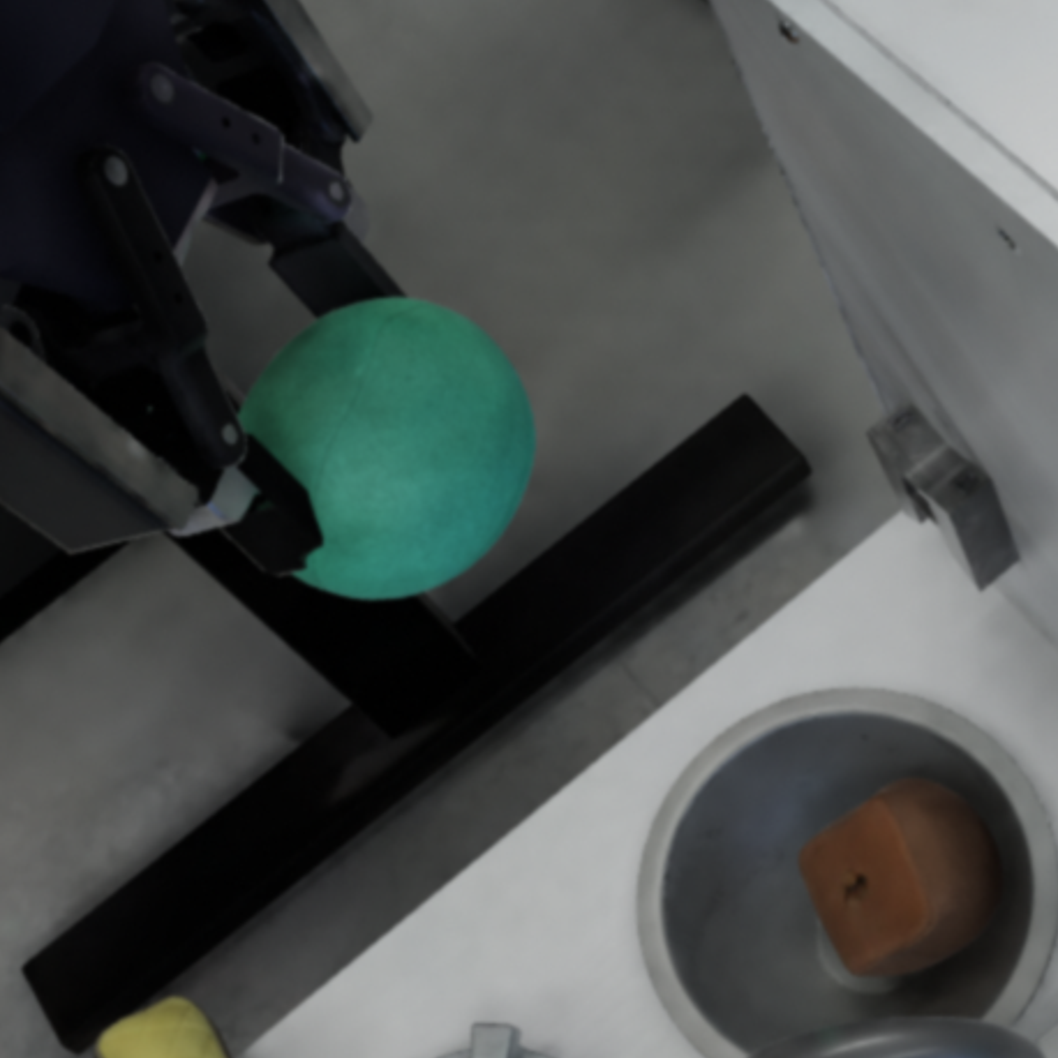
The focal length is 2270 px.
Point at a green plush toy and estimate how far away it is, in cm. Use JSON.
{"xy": [389, 488], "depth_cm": 48.1}
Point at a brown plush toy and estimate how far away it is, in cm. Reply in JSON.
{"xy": [902, 876], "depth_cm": 85.9}
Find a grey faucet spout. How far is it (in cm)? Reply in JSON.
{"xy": [865, 1056], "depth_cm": 67.5}
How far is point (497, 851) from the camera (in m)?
0.929
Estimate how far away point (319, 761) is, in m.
1.456
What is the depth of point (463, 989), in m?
0.906
